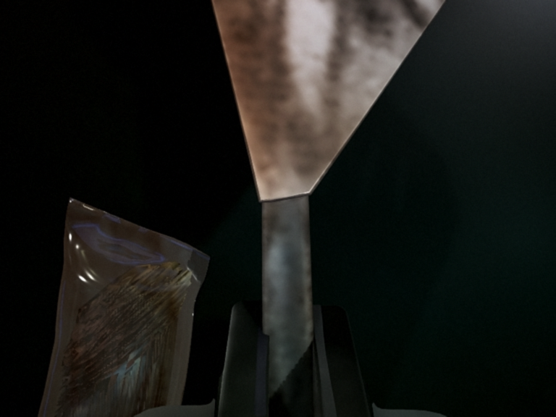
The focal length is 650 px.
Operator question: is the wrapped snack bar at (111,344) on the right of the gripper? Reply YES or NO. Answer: NO
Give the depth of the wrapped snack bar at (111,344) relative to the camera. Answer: approx. 17.3 cm
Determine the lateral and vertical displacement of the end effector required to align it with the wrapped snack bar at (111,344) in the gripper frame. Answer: left by 4.7 cm, then down by 2.8 cm
